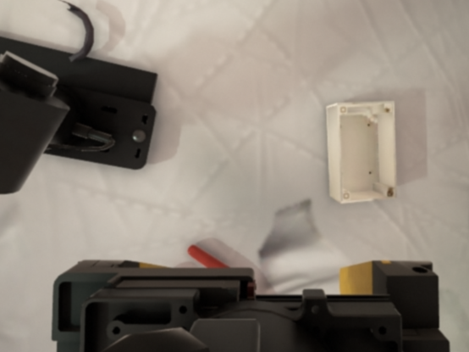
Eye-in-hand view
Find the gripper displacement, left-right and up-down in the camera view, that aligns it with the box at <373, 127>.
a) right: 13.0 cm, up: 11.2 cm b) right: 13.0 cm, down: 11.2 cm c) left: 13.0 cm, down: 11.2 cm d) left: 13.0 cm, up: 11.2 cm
a) right: 13.0 cm, up: 11.2 cm
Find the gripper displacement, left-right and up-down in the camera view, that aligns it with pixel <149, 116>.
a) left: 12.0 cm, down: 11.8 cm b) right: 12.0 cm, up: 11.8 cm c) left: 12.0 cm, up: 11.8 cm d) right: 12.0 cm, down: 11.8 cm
c) left: 12.0 cm, up: 11.8 cm
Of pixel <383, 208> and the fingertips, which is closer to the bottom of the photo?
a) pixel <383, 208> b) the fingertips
b) the fingertips
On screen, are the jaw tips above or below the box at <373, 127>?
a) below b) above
a) below
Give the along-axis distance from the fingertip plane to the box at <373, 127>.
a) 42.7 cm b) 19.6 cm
b) 19.6 cm
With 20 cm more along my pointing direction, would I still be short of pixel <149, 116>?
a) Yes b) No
b) No
